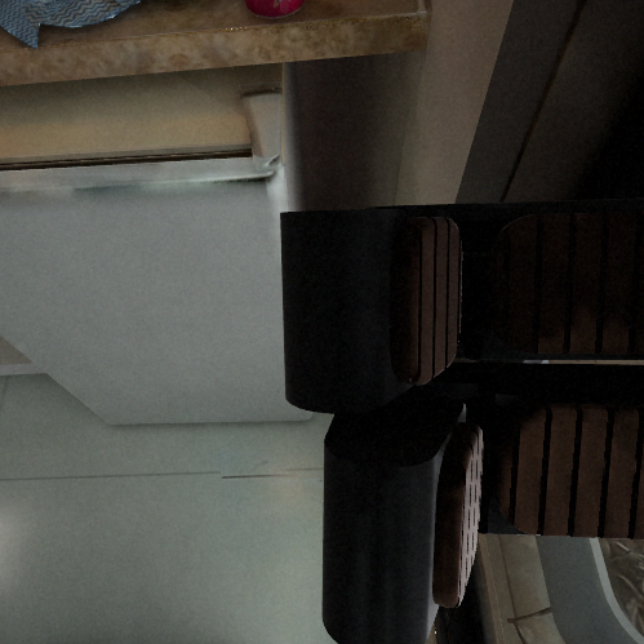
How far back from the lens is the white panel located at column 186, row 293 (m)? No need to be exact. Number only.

0.70

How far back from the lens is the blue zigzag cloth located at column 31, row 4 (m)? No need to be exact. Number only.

0.51

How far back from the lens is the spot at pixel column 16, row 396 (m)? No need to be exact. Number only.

1.25

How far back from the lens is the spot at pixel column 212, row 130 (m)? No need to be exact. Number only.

0.54

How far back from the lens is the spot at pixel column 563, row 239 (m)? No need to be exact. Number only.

0.07

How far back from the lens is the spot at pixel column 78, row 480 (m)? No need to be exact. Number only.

1.15

